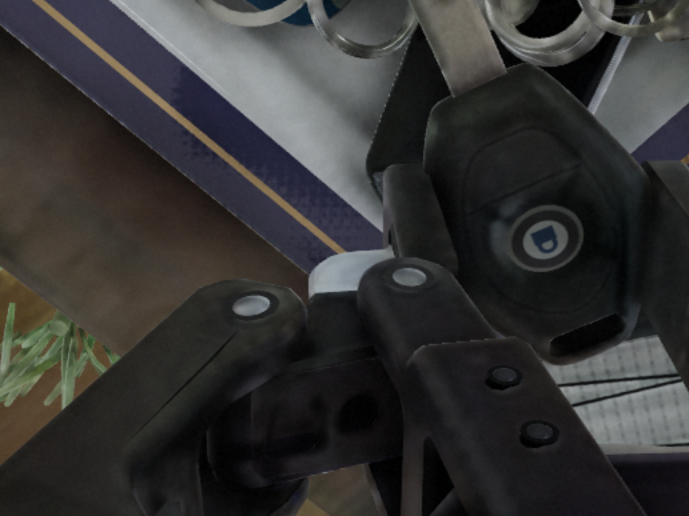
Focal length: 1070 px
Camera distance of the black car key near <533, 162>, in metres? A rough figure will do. around 0.16 metres
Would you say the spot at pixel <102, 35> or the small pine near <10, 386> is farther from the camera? the small pine near <10, 386>
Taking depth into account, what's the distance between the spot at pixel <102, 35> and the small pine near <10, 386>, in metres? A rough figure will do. around 0.50 metres
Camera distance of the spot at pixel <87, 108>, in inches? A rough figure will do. around 9 inches
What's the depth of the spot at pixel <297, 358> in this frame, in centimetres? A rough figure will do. around 12 centimetres
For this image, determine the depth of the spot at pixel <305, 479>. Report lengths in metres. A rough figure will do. around 0.13 metres
